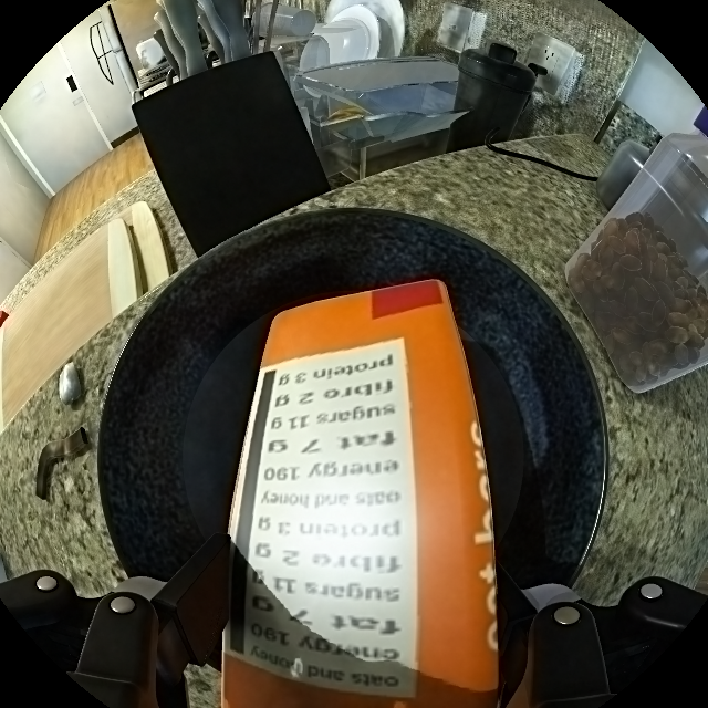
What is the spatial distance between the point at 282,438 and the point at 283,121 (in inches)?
10.04

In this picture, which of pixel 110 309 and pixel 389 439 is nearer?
pixel 389 439

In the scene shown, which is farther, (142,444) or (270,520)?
(142,444)

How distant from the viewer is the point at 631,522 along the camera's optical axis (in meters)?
0.110

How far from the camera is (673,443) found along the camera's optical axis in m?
0.126

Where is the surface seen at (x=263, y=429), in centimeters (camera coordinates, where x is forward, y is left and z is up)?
(8.6, 2.8, -2.3)

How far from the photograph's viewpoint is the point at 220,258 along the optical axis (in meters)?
0.110

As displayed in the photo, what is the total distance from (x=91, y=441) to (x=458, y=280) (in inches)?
9.10

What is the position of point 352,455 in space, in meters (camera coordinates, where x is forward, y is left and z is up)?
(0.071, 0.000, -0.025)

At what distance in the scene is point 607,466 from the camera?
75 millimetres

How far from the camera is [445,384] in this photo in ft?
0.241

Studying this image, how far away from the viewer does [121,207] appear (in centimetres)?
37.2

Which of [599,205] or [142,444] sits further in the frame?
[599,205]

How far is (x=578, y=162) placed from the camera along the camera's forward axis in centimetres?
24.9

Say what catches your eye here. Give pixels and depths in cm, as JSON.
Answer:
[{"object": "clear tub", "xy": [422, 104], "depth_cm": 26.9}, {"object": "knife", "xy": [195, 68], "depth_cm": 14.4}, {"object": "orange snack package", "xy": [395, 470], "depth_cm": 6.5}]

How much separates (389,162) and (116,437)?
38.4cm

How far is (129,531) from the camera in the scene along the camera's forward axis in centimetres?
7.4

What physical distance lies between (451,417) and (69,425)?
0.756 ft
